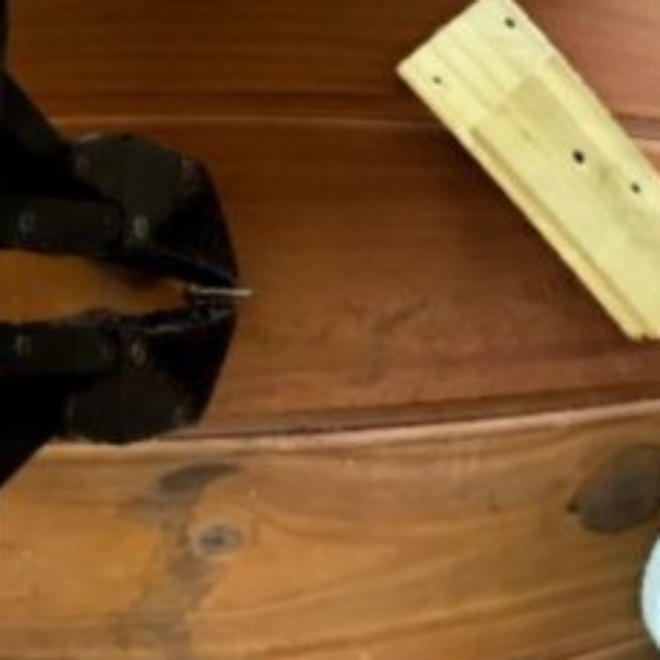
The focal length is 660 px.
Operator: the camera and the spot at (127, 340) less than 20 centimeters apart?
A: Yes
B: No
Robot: A
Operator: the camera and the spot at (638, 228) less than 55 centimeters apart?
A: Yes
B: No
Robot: A
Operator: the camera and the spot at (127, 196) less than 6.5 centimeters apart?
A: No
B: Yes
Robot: A
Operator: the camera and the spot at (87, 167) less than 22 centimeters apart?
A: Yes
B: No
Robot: A
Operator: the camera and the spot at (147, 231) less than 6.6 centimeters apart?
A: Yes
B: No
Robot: B
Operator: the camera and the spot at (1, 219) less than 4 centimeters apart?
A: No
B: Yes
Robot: A
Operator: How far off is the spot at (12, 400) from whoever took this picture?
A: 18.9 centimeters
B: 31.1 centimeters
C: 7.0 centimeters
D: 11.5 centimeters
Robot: D
